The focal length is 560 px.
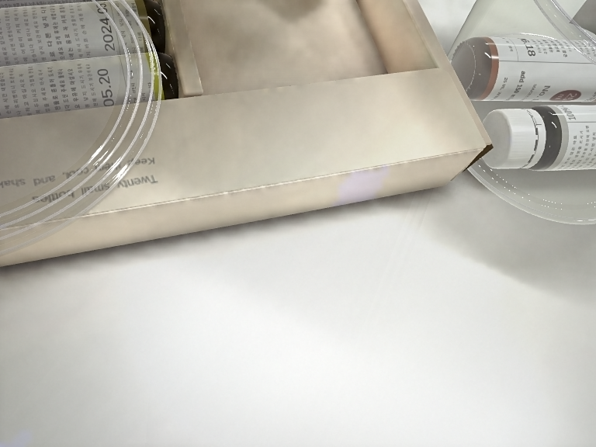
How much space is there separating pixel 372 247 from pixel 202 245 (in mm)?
56

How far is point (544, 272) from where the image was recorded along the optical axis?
0.639 feet

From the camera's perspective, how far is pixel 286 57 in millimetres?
217

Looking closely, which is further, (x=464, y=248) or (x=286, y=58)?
(x=286, y=58)

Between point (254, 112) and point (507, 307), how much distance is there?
0.345 feet

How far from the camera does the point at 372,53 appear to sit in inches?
8.91

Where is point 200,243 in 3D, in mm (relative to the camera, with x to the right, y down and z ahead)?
(-31, 6, 177)

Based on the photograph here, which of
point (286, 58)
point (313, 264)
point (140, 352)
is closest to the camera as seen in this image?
point (140, 352)

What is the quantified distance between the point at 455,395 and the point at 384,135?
83 millimetres

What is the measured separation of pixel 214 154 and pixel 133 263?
43mm

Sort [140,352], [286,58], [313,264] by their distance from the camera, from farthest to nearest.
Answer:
[286,58], [313,264], [140,352]

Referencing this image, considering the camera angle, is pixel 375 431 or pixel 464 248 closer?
pixel 375 431

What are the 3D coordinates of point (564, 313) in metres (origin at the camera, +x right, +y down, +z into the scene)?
(0.091, 0.031, 0.189)

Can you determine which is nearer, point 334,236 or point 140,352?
point 140,352

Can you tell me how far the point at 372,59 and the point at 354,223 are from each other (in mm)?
76

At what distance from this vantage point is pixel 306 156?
16.5 cm

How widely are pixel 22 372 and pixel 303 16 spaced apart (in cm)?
16.7

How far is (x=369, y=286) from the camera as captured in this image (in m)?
0.180

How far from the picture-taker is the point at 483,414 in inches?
6.59

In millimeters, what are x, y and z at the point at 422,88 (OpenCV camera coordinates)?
(42, -45, 186)

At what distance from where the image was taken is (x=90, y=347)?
0.512ft

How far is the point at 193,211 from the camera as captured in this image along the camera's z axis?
0.528ft

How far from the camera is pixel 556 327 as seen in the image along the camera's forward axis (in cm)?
18.6
